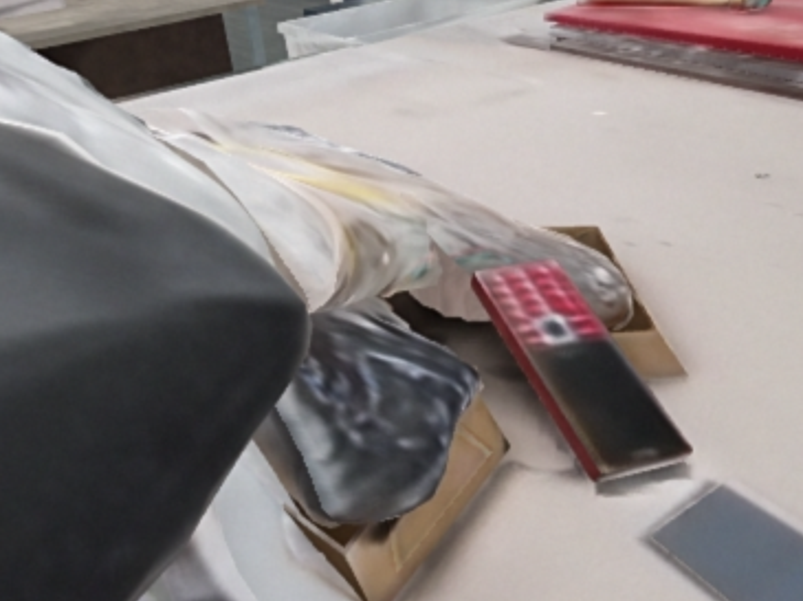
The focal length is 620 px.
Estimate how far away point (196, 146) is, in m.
0.335
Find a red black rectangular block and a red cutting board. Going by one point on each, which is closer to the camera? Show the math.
Red black rectangular block: at (575, 386), depth: about 33.5 cm
Red cutting board: at (784, 23), depth: about 86.6 cm
Compare the depths: 33.5 < 86.6
Answer: red black rectangular block
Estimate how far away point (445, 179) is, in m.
0.653
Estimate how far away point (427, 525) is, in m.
0.299
